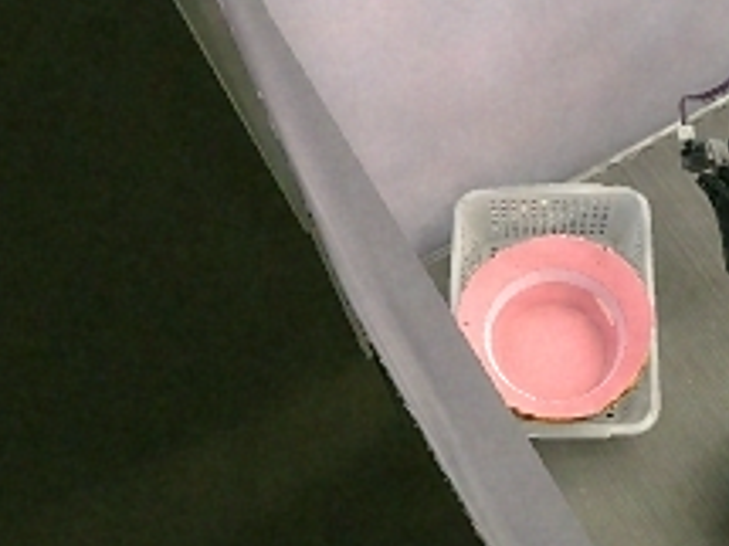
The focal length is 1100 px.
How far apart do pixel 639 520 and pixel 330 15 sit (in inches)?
30.68

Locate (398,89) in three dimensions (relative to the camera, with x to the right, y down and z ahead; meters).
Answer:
(0.040, -0.209, 1.264)

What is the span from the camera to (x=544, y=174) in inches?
64.78

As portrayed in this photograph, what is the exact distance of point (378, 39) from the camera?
116.5cm

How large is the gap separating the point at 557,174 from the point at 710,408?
16.51 inches

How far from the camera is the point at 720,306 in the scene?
5.019ft

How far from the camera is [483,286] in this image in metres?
1.436

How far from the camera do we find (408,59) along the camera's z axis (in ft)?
4.014

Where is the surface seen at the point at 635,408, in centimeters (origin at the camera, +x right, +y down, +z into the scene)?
(35.6, 17.8, 143.6)

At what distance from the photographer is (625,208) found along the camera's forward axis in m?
1.519

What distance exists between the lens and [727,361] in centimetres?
150.0

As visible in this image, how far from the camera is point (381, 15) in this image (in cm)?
113.5

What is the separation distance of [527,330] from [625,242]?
0.188m
